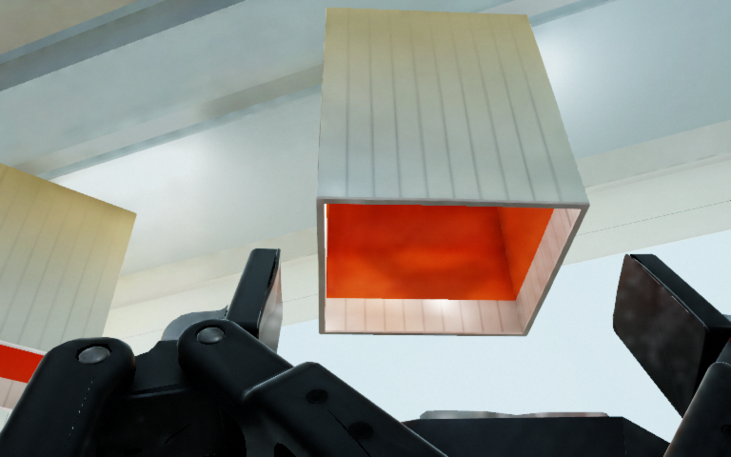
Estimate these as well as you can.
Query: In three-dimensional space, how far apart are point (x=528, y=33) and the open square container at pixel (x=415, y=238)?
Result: 0.083m
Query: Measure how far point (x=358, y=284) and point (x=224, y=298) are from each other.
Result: 0.112m
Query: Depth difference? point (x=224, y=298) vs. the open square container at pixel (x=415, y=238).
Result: 0.073m
